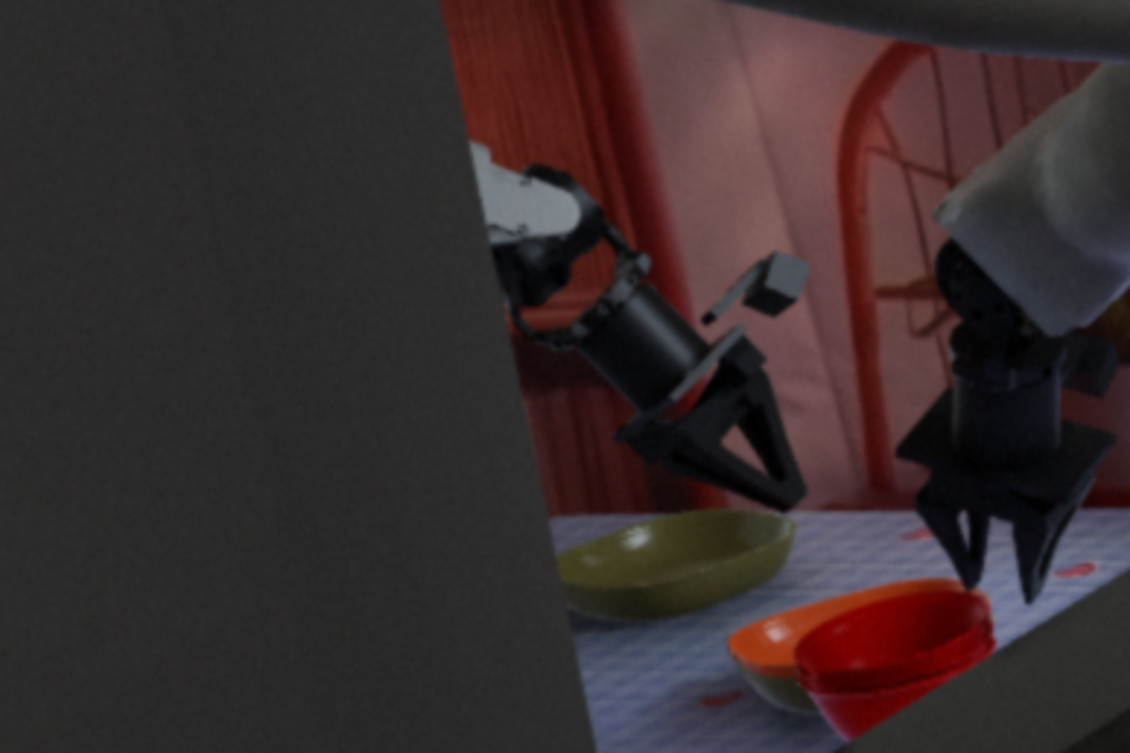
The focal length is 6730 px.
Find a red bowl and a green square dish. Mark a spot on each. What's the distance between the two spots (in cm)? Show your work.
Red bowl: at (912, 649), depth: about 376.8 cm
Green square dish: at (757, 550), depth: about 409.2 cm
Gap across the image: about 11.1 cm
Depth gap = 409.2 - 376.8 = 32.4 cm
Total distance = sqrt(gap across the image^2 + depth gap^2) = sqrt(11.1^2 + 32.4^2) = 34.2 cm
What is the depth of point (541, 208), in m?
3.88
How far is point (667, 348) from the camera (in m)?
3.91
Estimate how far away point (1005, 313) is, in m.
3.55
